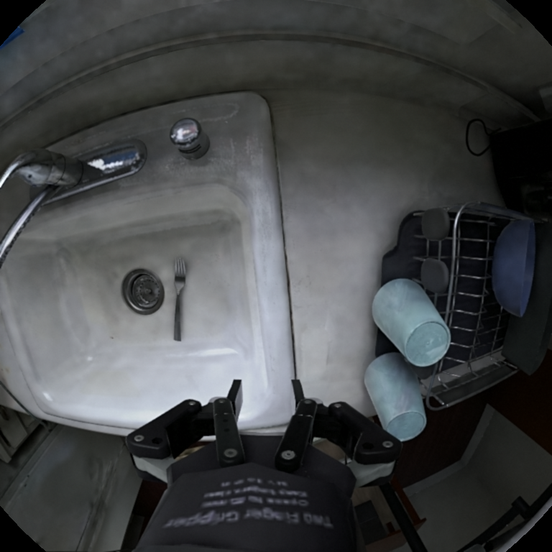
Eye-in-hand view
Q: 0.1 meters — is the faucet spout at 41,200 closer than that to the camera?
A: nope
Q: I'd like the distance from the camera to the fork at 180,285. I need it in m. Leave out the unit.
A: 0.522
